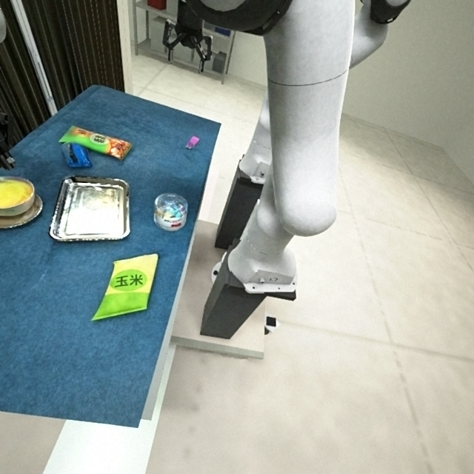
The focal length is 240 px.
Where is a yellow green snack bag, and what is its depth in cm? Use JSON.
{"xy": [128, 278], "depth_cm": 59.0}
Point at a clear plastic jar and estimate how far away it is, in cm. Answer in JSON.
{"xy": [175, 207], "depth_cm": 72.6}
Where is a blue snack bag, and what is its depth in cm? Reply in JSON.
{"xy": [80, 155], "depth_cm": 80.9}
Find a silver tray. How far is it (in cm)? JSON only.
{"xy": [82, 205], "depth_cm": 72.1}
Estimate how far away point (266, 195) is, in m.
0.538
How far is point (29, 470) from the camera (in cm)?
84.8
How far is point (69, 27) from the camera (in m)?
1.097
